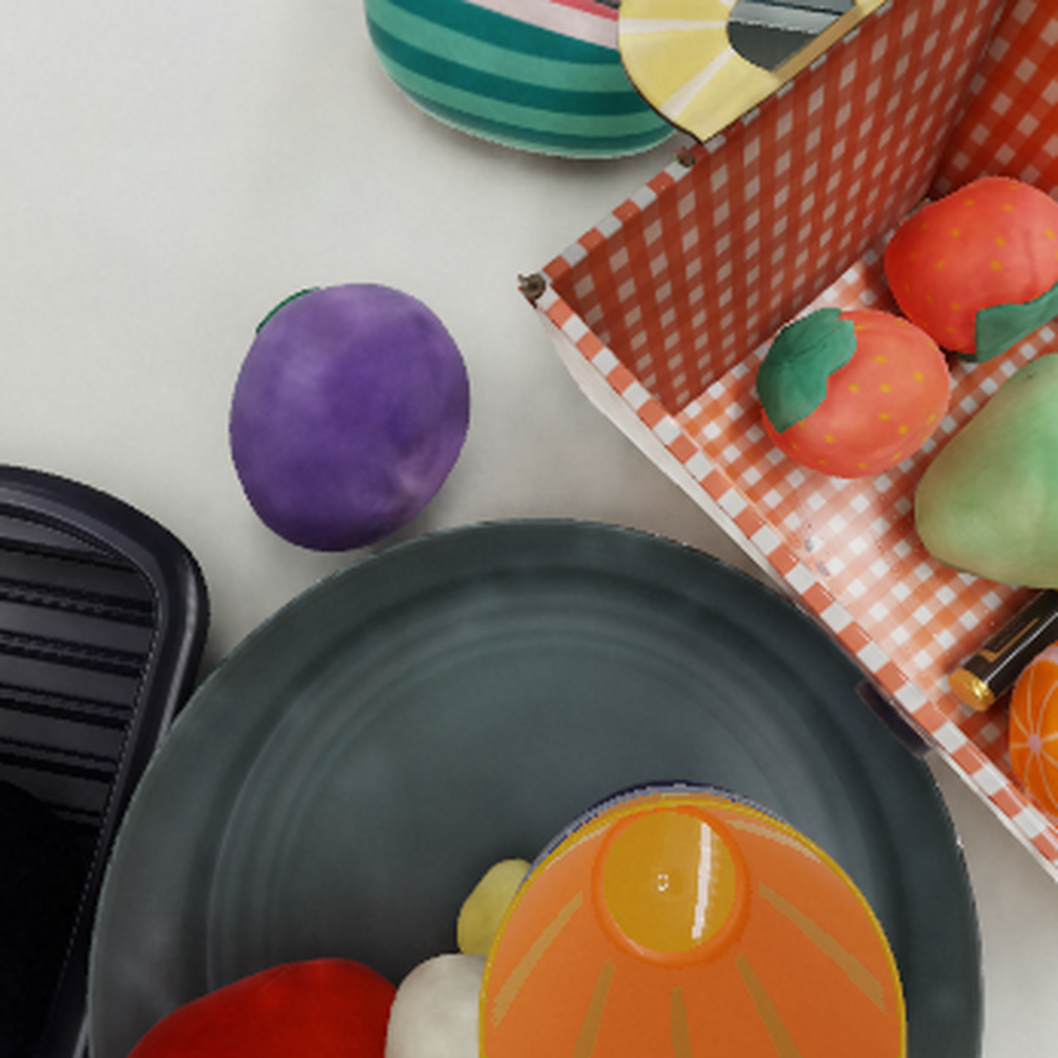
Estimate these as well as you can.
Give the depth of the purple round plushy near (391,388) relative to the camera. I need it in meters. The camera is 0.190 meters from the purple round plushy near (391,388).
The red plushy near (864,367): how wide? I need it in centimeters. 5.5 centimeters
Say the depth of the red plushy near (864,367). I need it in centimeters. 18.7 centimeters or so.
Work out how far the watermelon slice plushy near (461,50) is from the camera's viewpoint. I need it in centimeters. It's about 22.6 centimeters away.
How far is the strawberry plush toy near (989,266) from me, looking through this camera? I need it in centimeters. About 19.6 centimeters.
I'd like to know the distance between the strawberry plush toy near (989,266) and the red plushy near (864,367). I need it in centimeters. The distance is about 5.3 centimeters.
